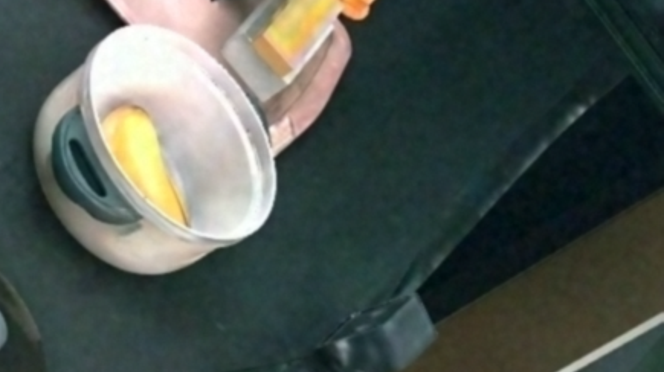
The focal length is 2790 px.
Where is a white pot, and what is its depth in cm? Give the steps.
Location: (219, 183)
Endpoints: (70, 74), (237, 242)
Size in the image = √((237 - 70)² + (242 - 74)²) = 237 px
Physical size ≈ 11.2 cm
Distance = focal length · physical size / size in the image = 2790 · 11.2 / 237 = 131.8 cm
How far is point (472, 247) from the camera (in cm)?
214.0
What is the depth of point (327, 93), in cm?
150.2
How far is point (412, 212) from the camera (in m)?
1.522
